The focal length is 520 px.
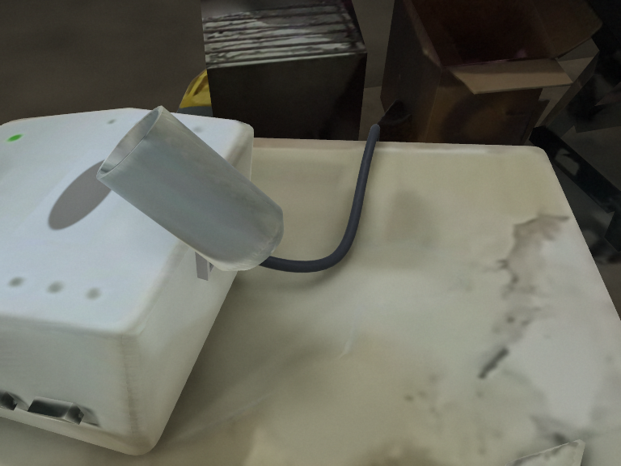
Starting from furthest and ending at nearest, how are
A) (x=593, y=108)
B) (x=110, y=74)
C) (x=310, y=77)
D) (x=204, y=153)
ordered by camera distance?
1. (x=110, y=74)
2. (x=593, y=108)
3. (x=310, y=77)
4. (x=204, y=153)

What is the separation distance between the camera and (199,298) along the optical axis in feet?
0.722

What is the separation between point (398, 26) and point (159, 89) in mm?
710

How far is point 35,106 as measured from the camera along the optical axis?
1.463 meters

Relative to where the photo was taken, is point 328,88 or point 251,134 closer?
point 251,134

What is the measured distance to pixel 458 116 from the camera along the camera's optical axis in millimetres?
1074

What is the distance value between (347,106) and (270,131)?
0.165m

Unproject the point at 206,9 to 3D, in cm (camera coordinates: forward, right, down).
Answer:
(110.5, -22.0, -47.3)

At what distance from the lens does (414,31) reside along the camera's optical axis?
115.2cm

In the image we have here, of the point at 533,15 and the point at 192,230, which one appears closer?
the point at 192,230

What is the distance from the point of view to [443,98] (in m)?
1.027

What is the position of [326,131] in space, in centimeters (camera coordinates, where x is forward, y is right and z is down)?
(110.1, 3.3, -21.4)

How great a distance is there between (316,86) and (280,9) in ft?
0.741

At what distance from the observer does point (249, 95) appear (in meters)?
0.997

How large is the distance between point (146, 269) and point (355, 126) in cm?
97.5

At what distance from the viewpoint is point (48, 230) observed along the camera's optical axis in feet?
0.609

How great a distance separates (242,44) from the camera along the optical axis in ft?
3.297
